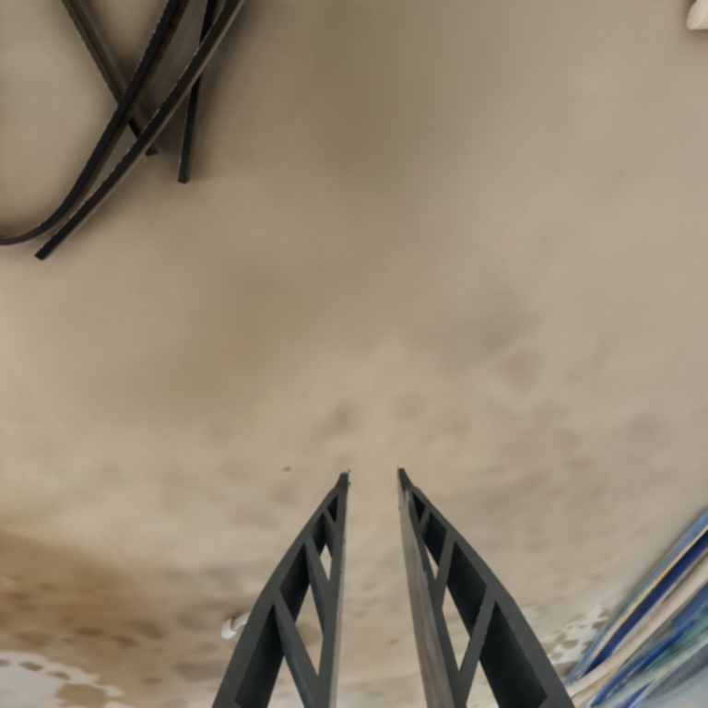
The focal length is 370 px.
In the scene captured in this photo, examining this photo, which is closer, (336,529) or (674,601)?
(336,529)

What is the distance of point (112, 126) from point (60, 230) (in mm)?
27

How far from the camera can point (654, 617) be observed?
0.261 metres

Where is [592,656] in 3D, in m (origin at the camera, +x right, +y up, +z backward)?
(0.197, -0.250, -0.308)

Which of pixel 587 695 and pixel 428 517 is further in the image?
pixel 587 695

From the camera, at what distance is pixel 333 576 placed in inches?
2.86

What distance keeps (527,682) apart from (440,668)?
0.047 ft

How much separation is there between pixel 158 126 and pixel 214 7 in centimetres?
2.8

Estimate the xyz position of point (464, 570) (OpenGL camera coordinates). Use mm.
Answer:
(23, -45, -78)

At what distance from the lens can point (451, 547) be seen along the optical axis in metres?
0.079

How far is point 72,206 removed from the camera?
97mm

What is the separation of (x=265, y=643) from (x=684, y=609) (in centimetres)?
37.6

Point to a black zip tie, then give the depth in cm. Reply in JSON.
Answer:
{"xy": [196, 67], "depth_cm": 8.1}

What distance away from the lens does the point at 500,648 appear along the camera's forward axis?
0.068 m

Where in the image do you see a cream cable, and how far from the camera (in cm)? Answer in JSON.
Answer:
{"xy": [692, 579], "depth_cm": 23.4}

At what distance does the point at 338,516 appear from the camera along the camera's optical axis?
0.088m

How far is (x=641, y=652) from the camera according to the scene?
1.051 ft

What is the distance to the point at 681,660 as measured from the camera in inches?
11.64
